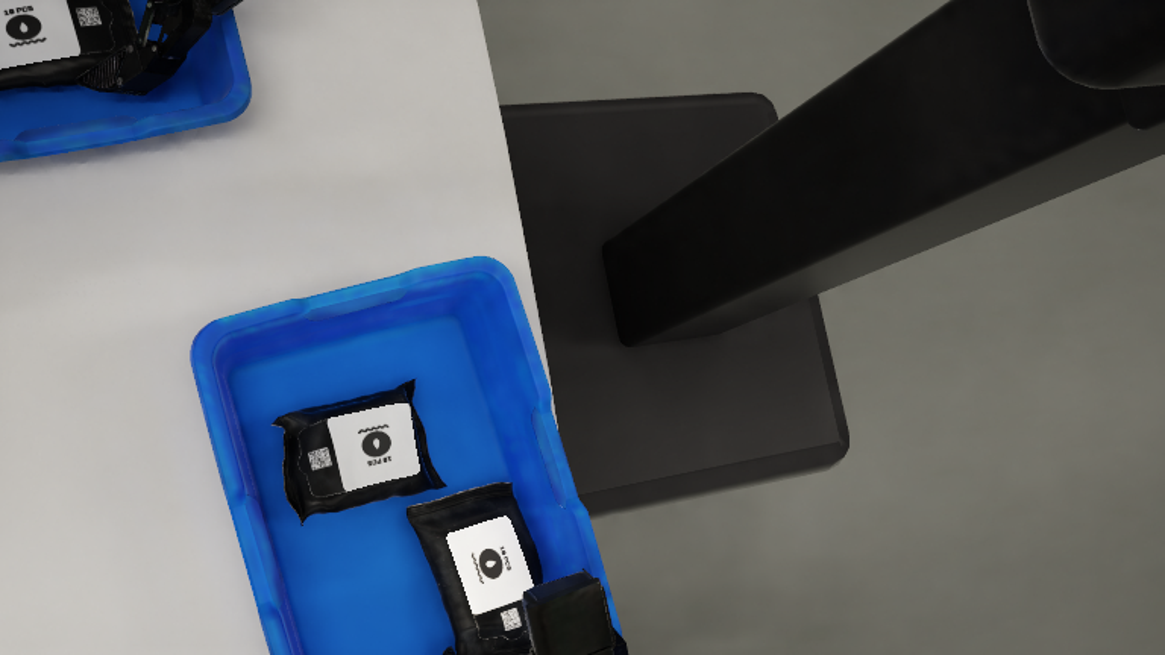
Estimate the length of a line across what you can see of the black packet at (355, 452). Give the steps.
Actual size ≈ 8.0 cm
Endpoints: (342, 400), (369, 503)
Size in pixels = √((369 − 342)² + (503 − 400)²) = 106 px
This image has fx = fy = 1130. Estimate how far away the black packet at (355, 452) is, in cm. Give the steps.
Depth = focal length × actual size ÷ size in pixels = 1130 × 8.0 ÷ 106 = 85.3 cm
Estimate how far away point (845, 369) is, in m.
1.94
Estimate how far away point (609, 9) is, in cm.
191.2
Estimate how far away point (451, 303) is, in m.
0.88
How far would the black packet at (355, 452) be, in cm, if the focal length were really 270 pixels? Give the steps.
Depth = focal length × actual size ÷ size in pixels = 270 × 8.0 ÷ 106 = 20.4 cm
